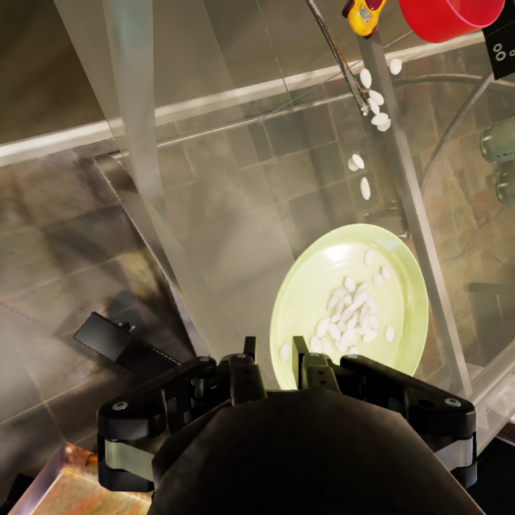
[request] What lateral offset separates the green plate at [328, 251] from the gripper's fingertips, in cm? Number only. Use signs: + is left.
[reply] -5.4
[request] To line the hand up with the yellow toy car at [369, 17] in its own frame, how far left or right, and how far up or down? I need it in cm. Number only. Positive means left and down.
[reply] [-9.1, -28.1]
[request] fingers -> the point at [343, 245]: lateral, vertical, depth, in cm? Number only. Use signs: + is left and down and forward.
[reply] [-7.1, -7.2, 8.8]
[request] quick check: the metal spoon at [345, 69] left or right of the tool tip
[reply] right
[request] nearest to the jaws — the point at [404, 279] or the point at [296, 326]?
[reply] point at [296, 326]
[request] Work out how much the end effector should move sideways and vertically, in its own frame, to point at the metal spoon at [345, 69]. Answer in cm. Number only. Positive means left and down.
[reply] [-7.0, -23.4]
